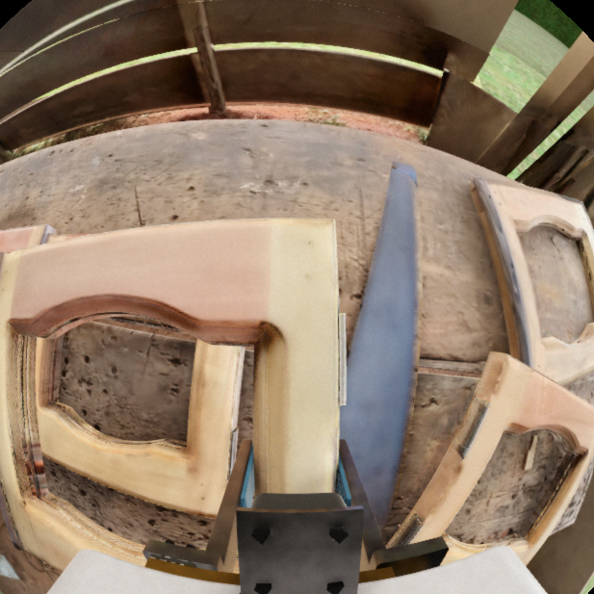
(1) Is the separation between the spot at column 89, row 409 and the camera under 500 millimeters? True or false?
Solution: true
(2) Could you estimate how far the spot at column 81, row 264 is from the camera?
Solution: 150 millimeters
(3) Going by depth from the camera, is the spot at column 190, row 470 the nearer one relative to the spot at column 122, row 300? True or false?
Solution: false
(4) Can you tell me which is farther away, the spot at column 517, row 513 or the spot at column 147, row 248?
Solution: the spot at column 517, row 513
(5) Please report the distance between the lens and the spot at column 92, row 277.
Solution: 148 millimeters
(6) Let me check the distance from the spot at column 92, row 277 to the spot at column 122, row 300.
Solution: 30 millimeters
